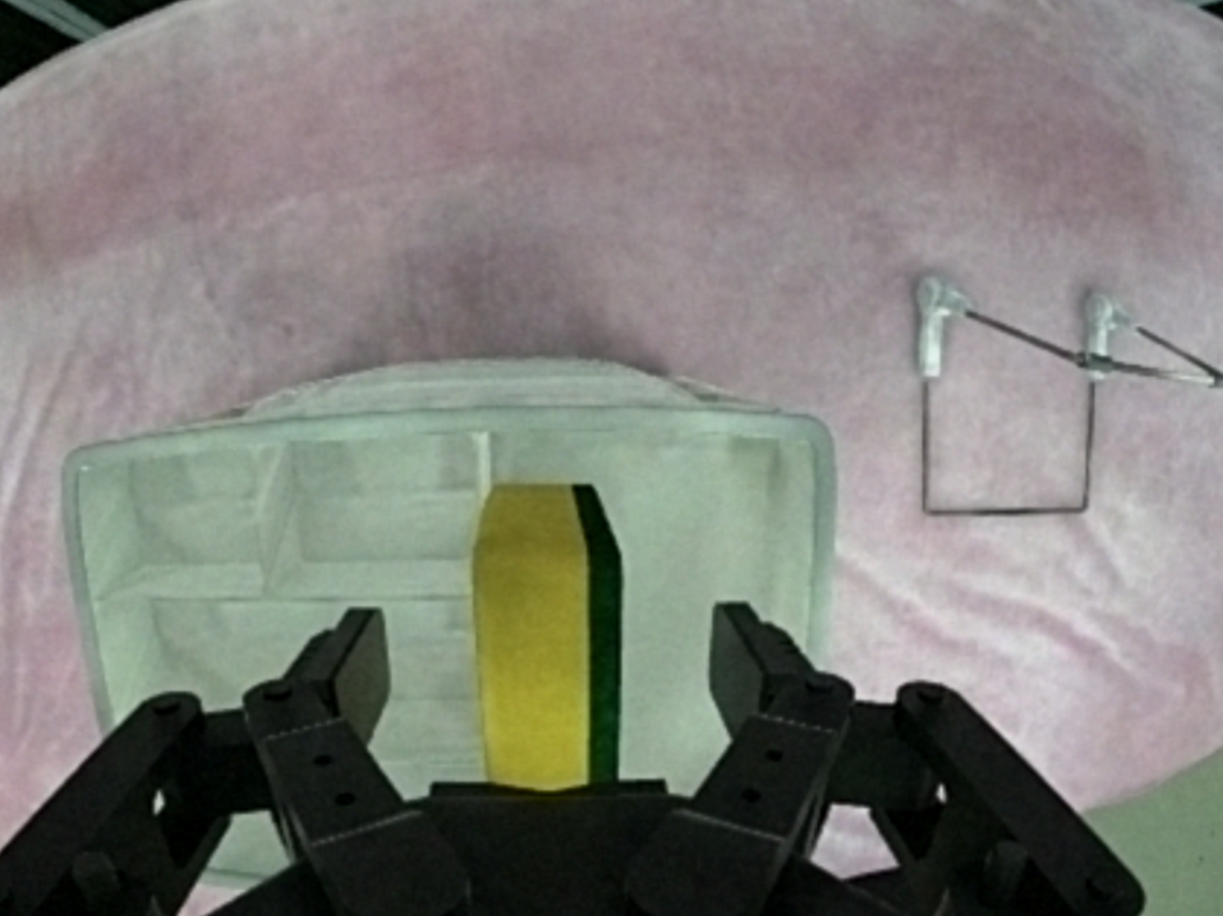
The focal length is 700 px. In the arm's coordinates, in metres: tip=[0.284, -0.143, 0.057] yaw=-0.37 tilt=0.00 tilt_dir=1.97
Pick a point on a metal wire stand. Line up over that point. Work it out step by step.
Metal wire stand: pixel (1101, 313)
Going straight down, the gripper lands at: (548, 571)
Error right in the picture ≈ 0.368 m
Error up in the picture ≈ 0.103 m
Picture right, in the arm's axes = (cos(yaw), sin(yaw)) = (cos(-0.37), sin(-0.37)) = (0.932, -0.362)
Picture up, in the arm's axes = (-sin(yaw), cos(yaw)) = (0.362, 0.932)
Move = error right * picture right + error up * picture up = 0.368 * (0.932, -0.362) + 0.103 * (0.362, 0.932) = (0.380, -0.037) m
Goal = tip + move = (0.284, -0.143) + (0.380, -0.037) = (0.664, -0.180) m
Distance to move = sqrt(0.380^2 + (-0.037)^2) = 0.382 m
Lined up before the move (within 0.02 m)? 0.382 >= 0.02, so no
